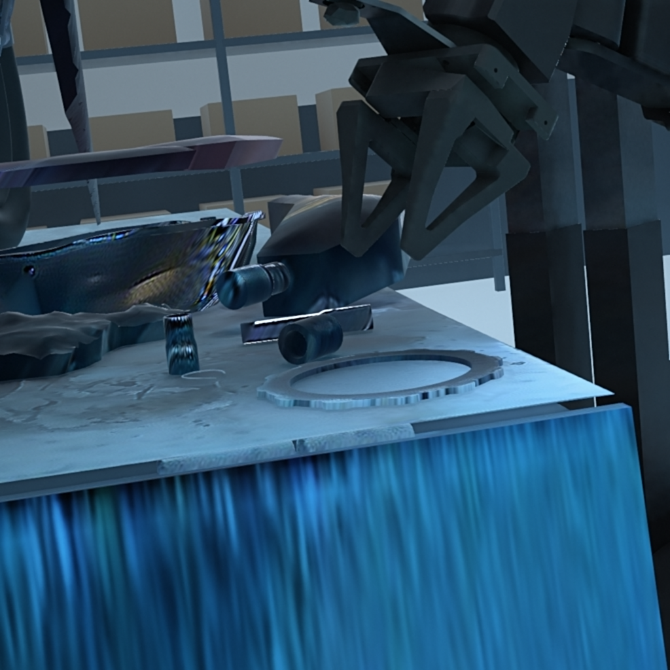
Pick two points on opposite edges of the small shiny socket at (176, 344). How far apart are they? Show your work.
Physical size ~ 1.8 cm
Edges: (165, 346), (196, 342)
Apparent size = sqrt((196 - 165)**2 + (346 - 342)**2) = 31 px
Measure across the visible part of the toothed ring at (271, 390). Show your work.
Physical size ~ 12.2 cm
Edges: (256, 389), (503, 368)
Apparent size = sqrt((503 - 256)**2 + (389 - 368)**2) = 248 px
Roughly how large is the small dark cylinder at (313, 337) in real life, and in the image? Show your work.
Physical size ~ 3.9 cm
Edges: (279, 349), (342, 329)
Apparent size = sqrt((342 - 279)**2 + (349 - 329)**2) = 66 px
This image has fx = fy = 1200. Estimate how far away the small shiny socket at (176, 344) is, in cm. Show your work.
Distance from the camera = focal length * physical size / apparent size = 1200 * 1.8 / 31 = 69.7 cm
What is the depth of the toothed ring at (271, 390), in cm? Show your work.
Distance from the camera = focal length * physical size / apparent size = 1200 * 12.2 / 248 = 59.0 cm
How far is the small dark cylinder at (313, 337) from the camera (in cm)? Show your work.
Distance from the camera = focal length * physical size / apparent size = 1200 * 3.9 / 66 = 70.9 cm
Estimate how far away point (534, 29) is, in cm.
62.1
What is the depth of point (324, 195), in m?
0.969
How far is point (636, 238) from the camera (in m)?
1.237
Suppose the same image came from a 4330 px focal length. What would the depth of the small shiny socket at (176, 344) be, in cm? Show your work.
Distance from the camera = focal length * physical size / apparent size = 4330 * 1.8 / 31 = 251.4 cm
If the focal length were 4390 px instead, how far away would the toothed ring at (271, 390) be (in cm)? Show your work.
Distance from the camera = focal length * physical size / apparent size = 4390 * 12.2 / 248 = 216.0 cm
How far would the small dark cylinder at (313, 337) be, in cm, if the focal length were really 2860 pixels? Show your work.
Distance from the camera = focal length * physical size / apparent size = 2860 * 3.9 / 66 = 169.0 cm
